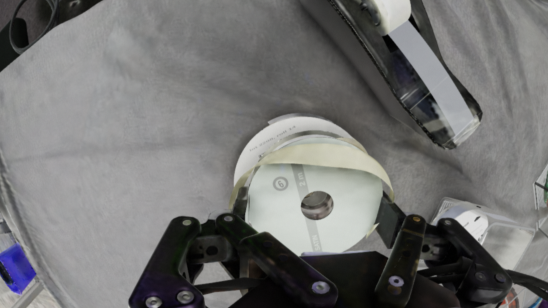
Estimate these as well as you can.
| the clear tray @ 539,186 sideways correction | 32.7 centimetres to the right |
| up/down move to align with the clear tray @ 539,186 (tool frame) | 2.1 centimetres down |
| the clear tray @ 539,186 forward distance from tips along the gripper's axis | 2.3 centimetres |
